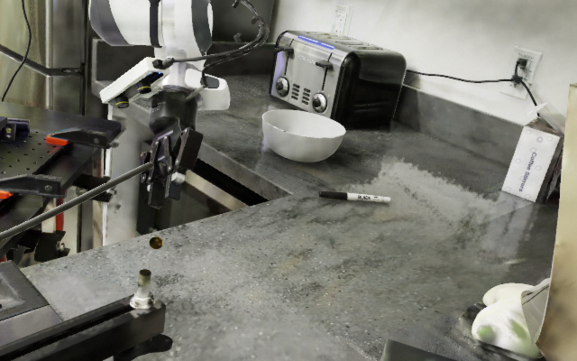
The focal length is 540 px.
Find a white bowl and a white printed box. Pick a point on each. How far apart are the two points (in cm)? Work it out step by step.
White bowl: at (293, 129), depth ≈ 116.6 cm
White printed box: at (543, 134), depth ≈ 105.4 cm
Offset in the image plane ≈ 48.7 cm
Depth offset = 116.6 - 105.4 = 11.2 cm
Total distance = sqrt(offset in the image plane^2 + depth offset^2) = sqrt(48.7^2 + 11.2^2) = 50.0 cm
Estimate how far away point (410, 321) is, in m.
0.642
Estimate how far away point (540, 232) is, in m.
0.957
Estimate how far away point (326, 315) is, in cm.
62.5
